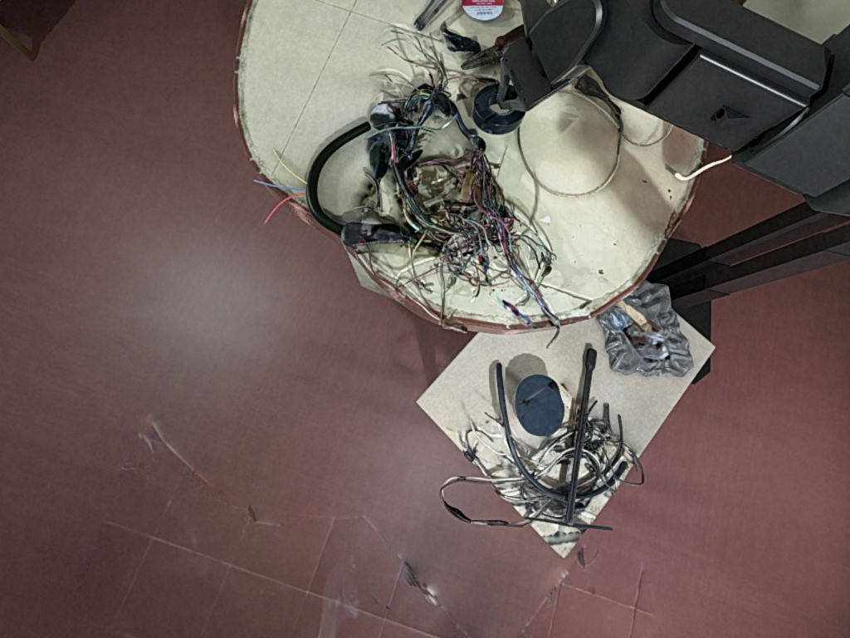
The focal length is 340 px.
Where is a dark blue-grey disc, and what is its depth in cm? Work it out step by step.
Pixel: (544, 393)
Edges: (538, 374), (538, 436)
Apparent span = 436 - 374 = 62 px
Actual span ≈ 11.6 cm
Depth = focal length × actual span / apparent span = 340 × 11.6 / 62 = 63.6 cm
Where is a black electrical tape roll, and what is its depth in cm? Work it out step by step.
Pixel: (495, 126)
Edges: (477, 93), (512, 131)
Apparent span = √((512 - 477)² + (131 - 93)²) = 52 px
Actual span ≈ 7.1 cm
Depth = focal length × actual span / apparent span = 340 × 7.1 / 52 = 46.4 cm
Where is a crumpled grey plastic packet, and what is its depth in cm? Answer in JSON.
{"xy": [636, 333], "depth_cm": 74.6}
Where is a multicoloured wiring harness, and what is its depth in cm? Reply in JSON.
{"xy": [501, 220], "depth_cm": 42.4}
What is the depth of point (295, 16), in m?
0.524
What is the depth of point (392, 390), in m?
1.502
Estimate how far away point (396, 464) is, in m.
1.443
